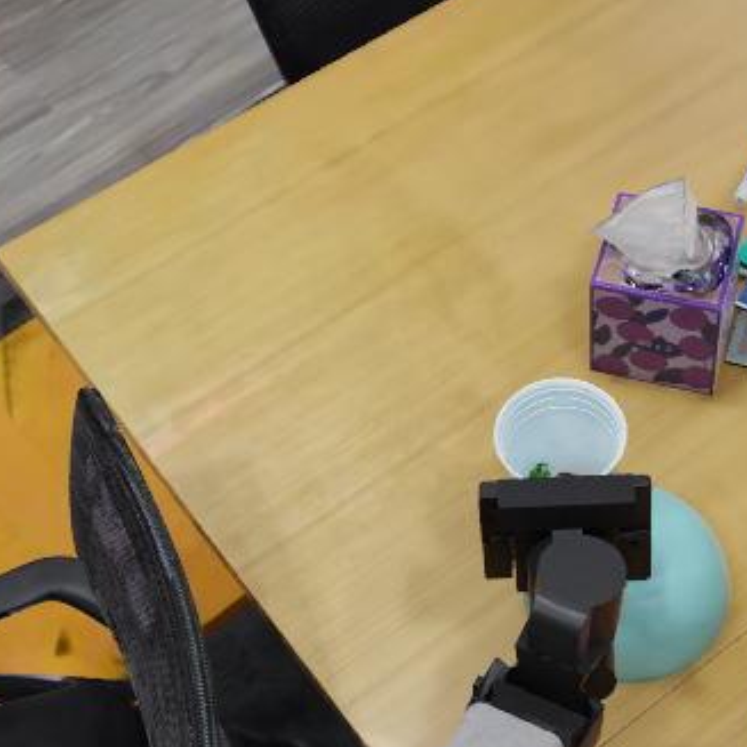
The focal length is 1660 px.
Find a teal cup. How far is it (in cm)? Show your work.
Position in the image: (569, 423)
Endpoints: (494, 428), (625, 428)
Apparent size = 625 − 494 = 131 px
Actual size ≈ 9.6 cm
Distance from the camera = focal length × actual size ÷ apparent size = 1660 × 9.6 ÷ 131 = 121.6 cm
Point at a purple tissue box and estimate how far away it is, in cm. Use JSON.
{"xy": [665, 325], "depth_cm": 141.5}
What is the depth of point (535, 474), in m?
1.282
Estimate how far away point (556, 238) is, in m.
1.598
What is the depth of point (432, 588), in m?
1.373
